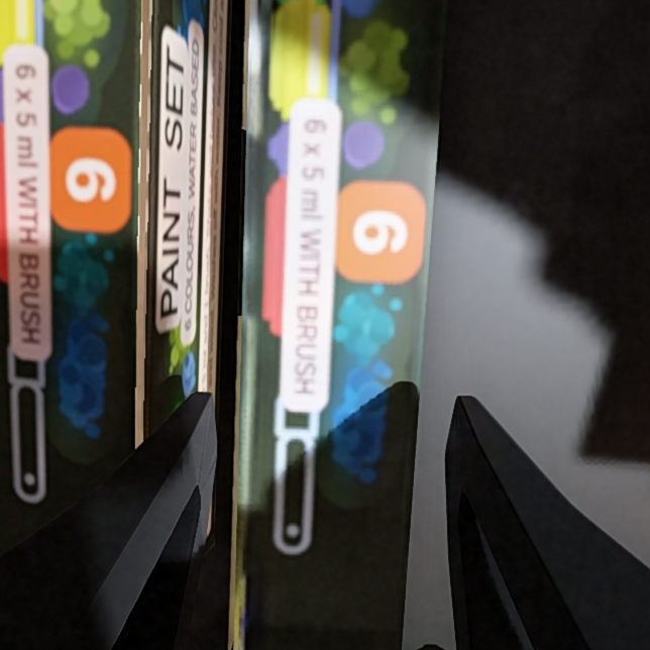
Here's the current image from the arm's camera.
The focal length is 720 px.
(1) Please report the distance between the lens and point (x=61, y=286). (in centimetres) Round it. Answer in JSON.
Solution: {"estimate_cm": 13}
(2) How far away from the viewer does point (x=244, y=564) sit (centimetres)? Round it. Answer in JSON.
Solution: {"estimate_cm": 14}
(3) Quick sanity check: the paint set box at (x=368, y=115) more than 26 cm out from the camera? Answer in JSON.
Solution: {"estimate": false}
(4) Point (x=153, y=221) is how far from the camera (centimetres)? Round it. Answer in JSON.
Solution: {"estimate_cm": 13}
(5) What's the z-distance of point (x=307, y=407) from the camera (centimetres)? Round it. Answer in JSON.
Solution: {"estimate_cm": 13}
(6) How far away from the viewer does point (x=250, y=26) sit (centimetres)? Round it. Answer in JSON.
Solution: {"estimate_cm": 12}
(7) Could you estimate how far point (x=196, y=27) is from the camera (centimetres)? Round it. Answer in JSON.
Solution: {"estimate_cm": 14}
